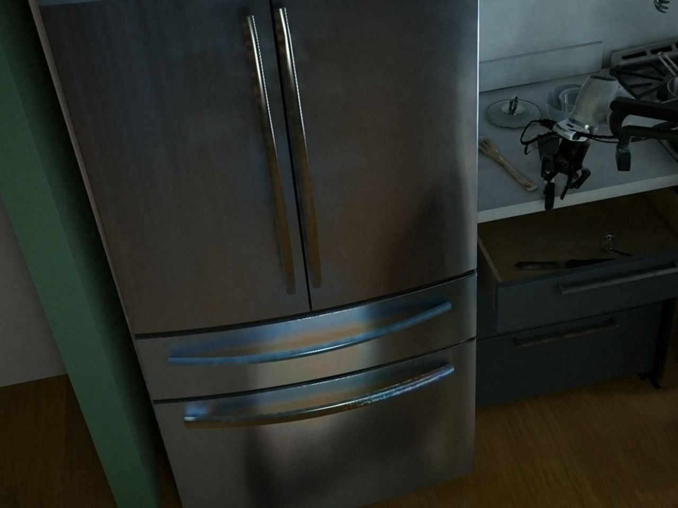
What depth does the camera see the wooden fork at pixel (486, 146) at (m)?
2.90m
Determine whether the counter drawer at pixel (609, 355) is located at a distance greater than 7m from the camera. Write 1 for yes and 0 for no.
0
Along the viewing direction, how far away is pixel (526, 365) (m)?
3.12m
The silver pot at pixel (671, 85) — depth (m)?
2.85m
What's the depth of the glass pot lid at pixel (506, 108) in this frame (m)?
3.03m
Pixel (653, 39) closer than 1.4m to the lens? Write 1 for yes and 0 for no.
0
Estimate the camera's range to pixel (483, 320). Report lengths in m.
2.95m
